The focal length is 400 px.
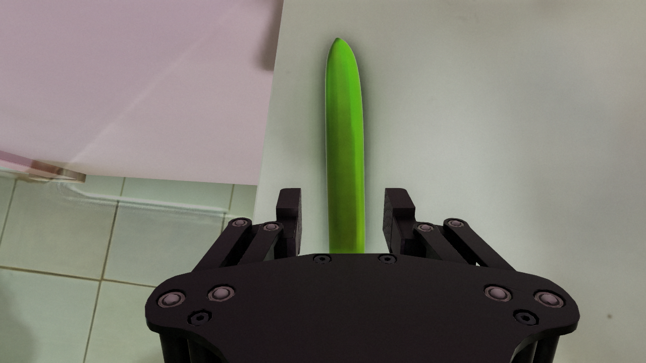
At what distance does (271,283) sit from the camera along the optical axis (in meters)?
0.09

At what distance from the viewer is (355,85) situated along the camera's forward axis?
0.654 feet

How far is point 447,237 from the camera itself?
125 mm

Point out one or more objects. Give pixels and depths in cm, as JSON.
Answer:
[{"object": "long green strip", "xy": [351, 148], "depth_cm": 19.3}]

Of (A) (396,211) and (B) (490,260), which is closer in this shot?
(B) (490,260)

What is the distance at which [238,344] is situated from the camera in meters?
0.07

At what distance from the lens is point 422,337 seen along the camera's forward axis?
0.244ft

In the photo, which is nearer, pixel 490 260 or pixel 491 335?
pixel 491 335

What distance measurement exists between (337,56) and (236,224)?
0.11 m

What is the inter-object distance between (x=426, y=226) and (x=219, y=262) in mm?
61

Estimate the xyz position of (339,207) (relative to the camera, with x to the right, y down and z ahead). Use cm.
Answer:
(0.8, 1.2, 19.0)

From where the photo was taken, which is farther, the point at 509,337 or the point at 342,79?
the point at 342,79

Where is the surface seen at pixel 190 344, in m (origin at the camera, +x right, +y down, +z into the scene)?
(-0.026, 0.032, 0.079)

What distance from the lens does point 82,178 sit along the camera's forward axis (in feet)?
3.93

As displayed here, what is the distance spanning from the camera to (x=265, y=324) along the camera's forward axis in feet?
0.25

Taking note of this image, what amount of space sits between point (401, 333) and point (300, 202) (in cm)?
7.8

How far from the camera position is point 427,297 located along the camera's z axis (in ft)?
0.28

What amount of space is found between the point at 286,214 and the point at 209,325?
6.2cm
